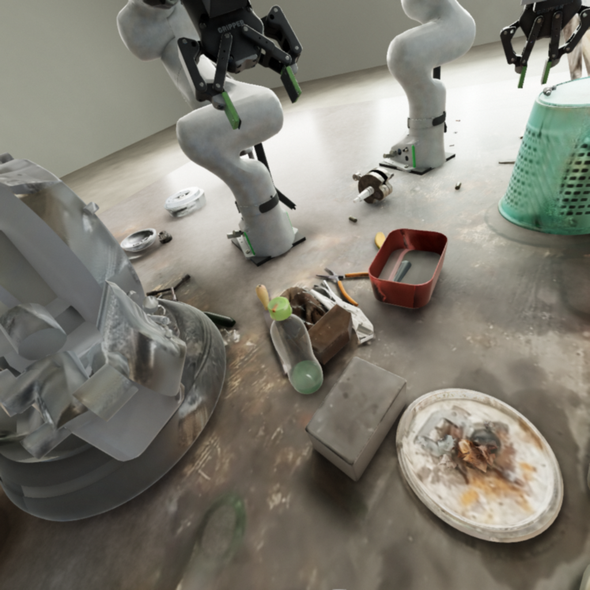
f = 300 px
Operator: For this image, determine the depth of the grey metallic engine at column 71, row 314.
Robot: I'd say 377 millimetres.
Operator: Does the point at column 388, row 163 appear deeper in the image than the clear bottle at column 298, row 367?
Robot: Yep.
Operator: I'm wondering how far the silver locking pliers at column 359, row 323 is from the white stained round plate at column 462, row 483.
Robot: About 295 millimetres, straight-line.
